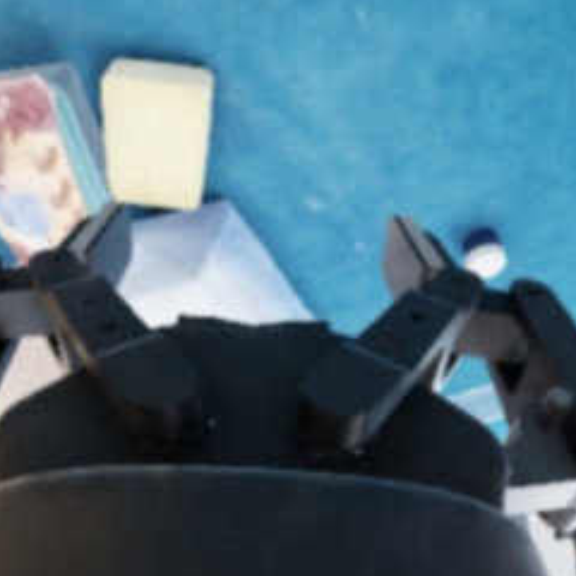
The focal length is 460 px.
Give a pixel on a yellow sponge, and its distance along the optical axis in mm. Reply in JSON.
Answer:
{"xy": [166, 128], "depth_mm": 280}

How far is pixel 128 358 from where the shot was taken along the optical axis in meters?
0.07

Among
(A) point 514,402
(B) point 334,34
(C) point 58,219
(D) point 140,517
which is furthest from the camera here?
(C) point 58,219

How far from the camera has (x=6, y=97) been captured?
0.22 m

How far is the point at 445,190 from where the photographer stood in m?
0.36

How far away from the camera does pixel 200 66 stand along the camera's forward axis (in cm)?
27.4

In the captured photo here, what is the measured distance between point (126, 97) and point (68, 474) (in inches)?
10.85

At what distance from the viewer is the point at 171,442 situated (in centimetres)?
6.4

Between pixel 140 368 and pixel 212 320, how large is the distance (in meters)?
0.03

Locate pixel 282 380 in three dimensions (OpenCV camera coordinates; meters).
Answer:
(-0.001, 0.016, 0.079)

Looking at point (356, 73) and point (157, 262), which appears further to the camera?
point (157, 262)

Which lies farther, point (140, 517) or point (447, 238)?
point (447, 238)

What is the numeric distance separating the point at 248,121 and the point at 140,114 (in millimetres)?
78

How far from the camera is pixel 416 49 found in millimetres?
262

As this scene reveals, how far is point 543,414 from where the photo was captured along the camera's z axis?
0.08 meters

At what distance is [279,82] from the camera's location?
28.5cm

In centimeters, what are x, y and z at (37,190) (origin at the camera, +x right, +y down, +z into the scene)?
(-15.5, -5.4, 25.3)
